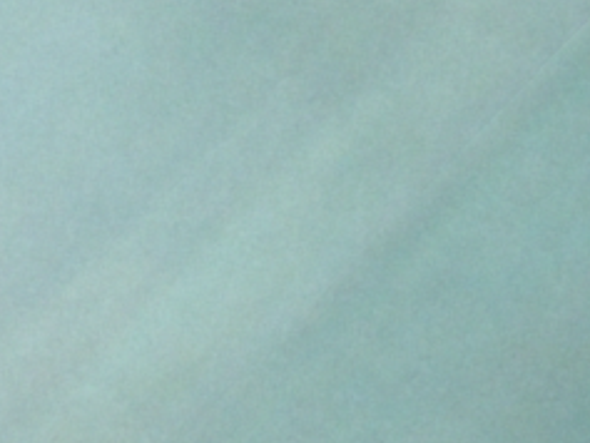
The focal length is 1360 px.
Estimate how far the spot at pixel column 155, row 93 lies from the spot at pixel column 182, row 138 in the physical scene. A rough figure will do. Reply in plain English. About 1 cm apart.
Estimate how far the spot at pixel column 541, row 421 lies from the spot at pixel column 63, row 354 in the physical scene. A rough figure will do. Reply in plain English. About 10 cm apart.
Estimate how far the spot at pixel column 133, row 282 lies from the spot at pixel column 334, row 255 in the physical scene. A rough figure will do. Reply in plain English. About 4 cm apart.
